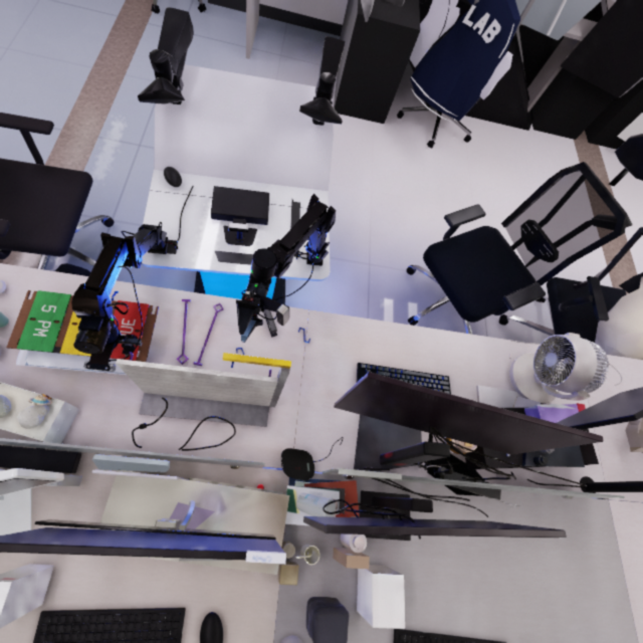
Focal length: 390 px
Checking: how far is the green plaque at (x=38, y=335) from my camera right now? Answer: ~1.18 m
Give me the range from the camera to the fan at (x=585, y=368). Answer: ~1.29 m
Estimate depth: the brown board at (x=24, y=310). Answer: ~1.20 m
Estimate the distance that separates the black rounded gadget at (x=301, y=466) and the green plaque at (x=38, y=335). Answer: ~0.90 m
